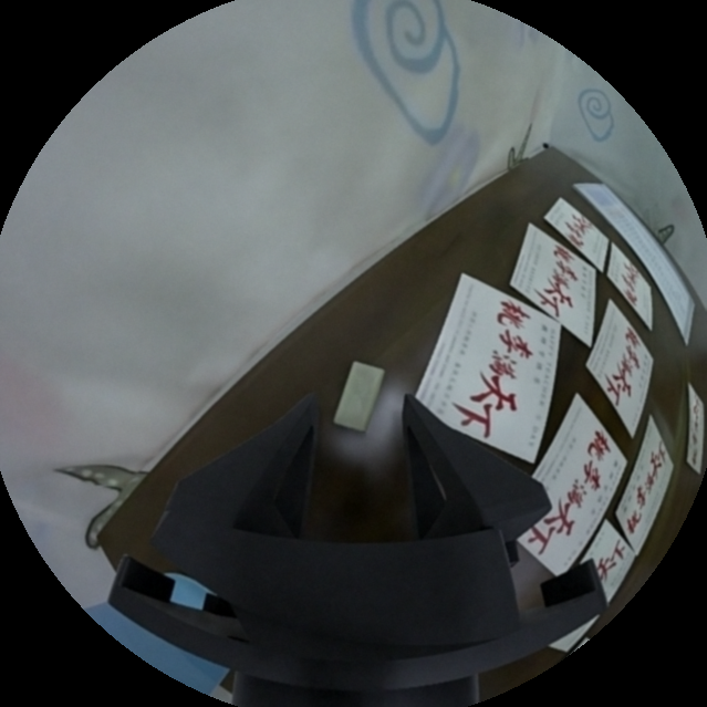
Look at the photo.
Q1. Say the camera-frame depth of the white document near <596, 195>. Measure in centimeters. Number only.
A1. 23.9

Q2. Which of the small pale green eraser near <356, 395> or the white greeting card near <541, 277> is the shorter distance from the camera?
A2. small pale green eraser

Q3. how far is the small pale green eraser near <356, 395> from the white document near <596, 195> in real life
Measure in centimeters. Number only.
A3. 53.0

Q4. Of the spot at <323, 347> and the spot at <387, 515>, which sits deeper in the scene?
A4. spot at <323, 347>

